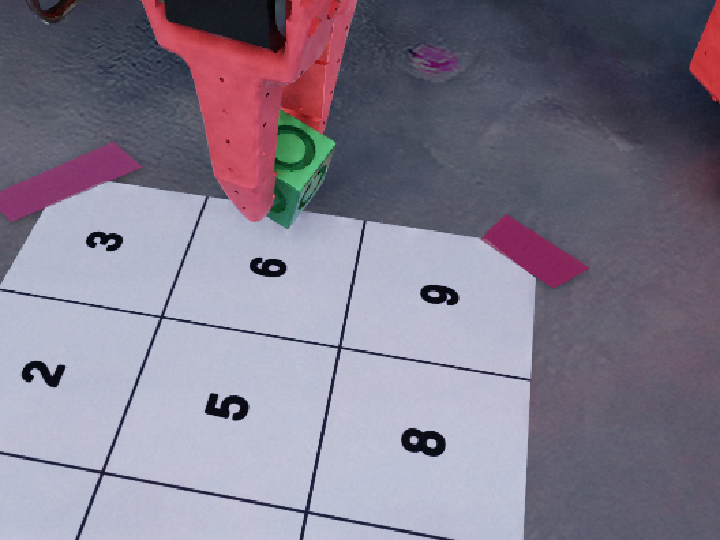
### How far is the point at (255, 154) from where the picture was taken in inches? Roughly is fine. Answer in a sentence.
It's roughly 10 in from the lens.

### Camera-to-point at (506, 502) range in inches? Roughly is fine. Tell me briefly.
Roughly 10 in from the viewpoint.

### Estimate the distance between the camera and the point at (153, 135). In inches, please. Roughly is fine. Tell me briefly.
Approximately 14 in.

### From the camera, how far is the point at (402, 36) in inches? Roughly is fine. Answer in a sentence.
It's roughly 16 in from the lens.

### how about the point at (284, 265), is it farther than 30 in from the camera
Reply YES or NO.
NO

